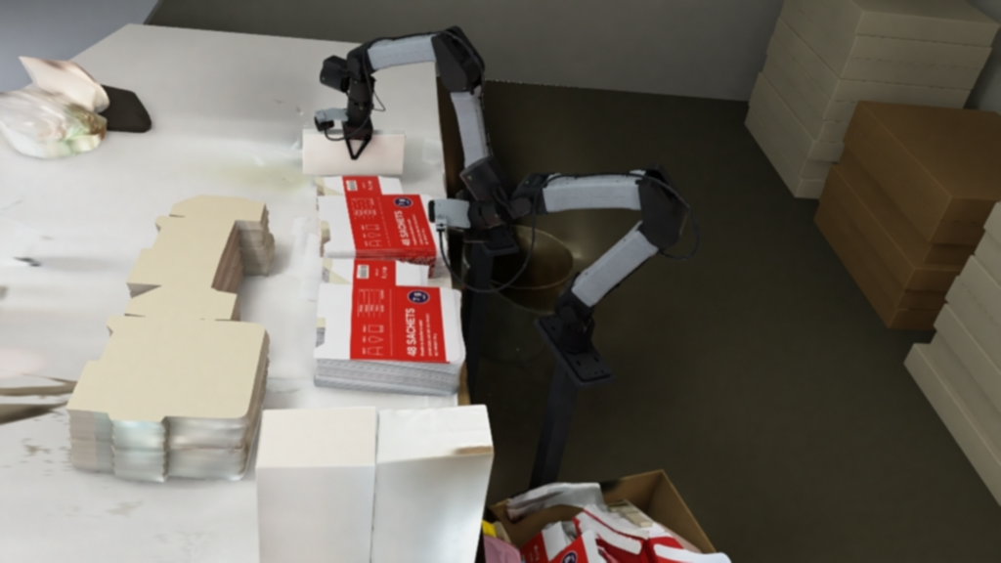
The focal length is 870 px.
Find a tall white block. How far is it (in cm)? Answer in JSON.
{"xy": [291, 466], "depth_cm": 110.3}
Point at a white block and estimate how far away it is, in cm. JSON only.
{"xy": [321, 149], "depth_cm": 209.5}
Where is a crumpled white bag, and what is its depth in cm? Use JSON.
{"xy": [60, 72], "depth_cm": 228.8}
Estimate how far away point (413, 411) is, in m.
1.204
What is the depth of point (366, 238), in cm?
188.3
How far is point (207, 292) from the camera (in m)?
1.569
